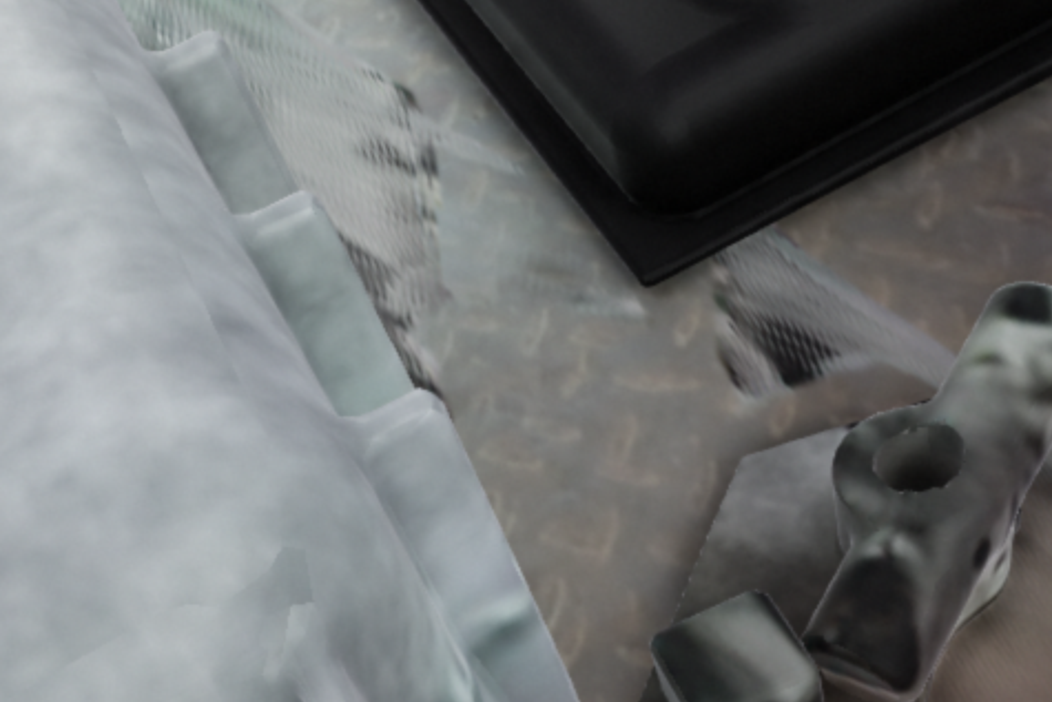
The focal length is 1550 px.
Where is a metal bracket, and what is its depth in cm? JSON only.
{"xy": [780, 687], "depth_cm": 42.3}
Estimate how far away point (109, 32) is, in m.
0.419
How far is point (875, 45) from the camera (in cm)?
56.5
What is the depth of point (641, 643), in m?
0.498
